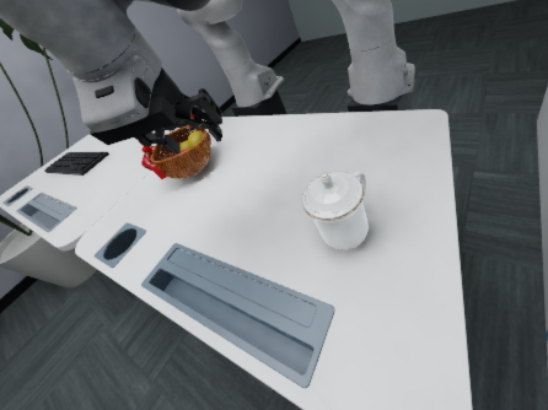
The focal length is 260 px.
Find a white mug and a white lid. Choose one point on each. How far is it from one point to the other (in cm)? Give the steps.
White mug: at (334, 231), depth ~ 37.2 cm
White lid: at (340, 189), depth ~ 35.6 cm
Offset in the image plane ~ 6.2 cm
Depth offset = 37.2 - 35.6 = 1.6 cm
Straight-line distance = sqrt(offset in the image plane**2 + depth offset**2) = sqrt(6.2**2 + 1.6**2) = 6.4 cm
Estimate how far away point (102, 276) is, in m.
1.668
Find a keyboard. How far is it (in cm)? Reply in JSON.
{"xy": [85, 160], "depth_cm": 107.4}
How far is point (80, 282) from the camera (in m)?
1.683
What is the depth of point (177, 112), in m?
0.383
